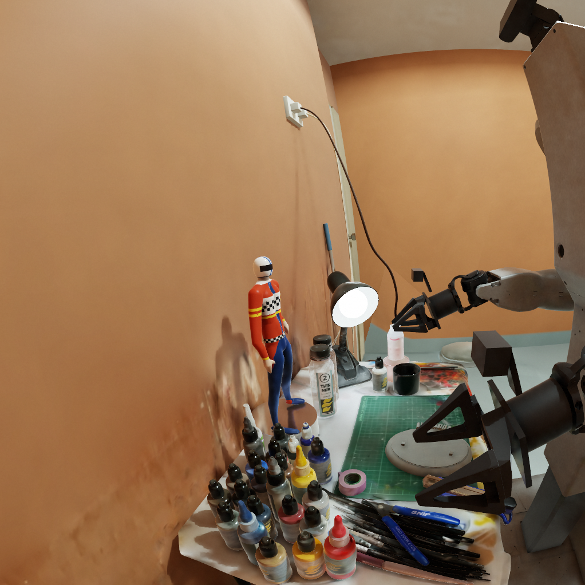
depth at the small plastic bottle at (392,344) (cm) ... 67.4
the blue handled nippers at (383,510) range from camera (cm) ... 32.2
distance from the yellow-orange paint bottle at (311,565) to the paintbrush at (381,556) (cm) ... 9.1
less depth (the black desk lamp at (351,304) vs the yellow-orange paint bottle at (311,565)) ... yellow-orange paint bottle
